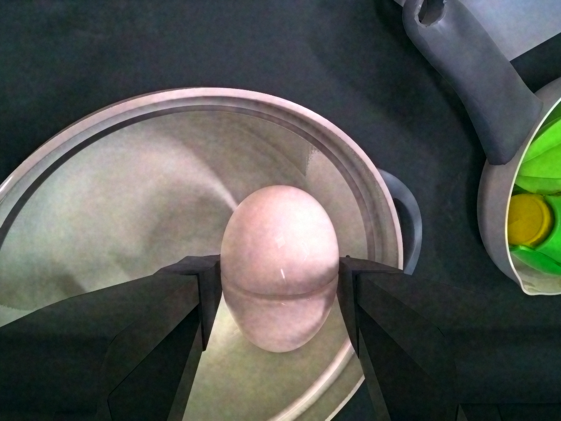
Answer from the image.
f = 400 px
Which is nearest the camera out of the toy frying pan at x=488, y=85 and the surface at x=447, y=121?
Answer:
toy frying pan at x=488, y=85
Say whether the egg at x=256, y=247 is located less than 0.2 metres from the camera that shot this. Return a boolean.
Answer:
true
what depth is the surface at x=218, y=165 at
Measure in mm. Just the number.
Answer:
150
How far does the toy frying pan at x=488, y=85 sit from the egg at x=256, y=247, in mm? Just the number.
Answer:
107
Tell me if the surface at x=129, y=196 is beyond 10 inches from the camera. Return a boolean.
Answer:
false
